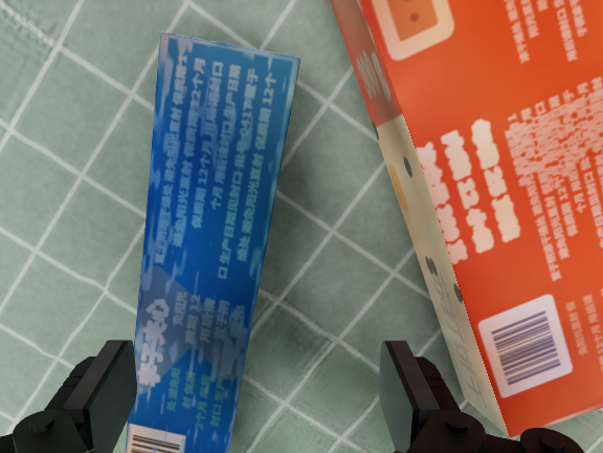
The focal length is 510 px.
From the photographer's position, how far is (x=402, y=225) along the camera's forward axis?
0.25m

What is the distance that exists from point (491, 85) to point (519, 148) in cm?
2.7

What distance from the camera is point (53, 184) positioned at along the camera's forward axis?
0.24 meters

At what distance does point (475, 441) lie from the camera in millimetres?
111

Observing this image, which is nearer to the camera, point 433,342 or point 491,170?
point 491,170

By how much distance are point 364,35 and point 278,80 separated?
0.04 meters

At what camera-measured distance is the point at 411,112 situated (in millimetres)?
192

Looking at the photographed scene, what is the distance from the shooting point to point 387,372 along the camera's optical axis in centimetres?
15.0

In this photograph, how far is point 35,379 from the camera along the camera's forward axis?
0.874 feet

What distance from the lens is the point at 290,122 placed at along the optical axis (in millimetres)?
236

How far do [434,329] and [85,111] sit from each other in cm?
20.3

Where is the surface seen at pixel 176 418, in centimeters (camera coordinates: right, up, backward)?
(-5.3, -8.2, -21.5)

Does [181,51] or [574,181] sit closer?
[181,51]

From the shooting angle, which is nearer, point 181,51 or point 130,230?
point 181,51

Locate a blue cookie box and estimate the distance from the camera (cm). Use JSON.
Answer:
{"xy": [196, 268], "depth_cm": 20.0}

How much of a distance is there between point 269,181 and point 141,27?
98 mm

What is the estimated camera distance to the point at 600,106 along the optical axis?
19.6 centimetres

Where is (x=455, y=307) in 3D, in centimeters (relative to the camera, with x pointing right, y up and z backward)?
(6.8, -3.6, -22.7)
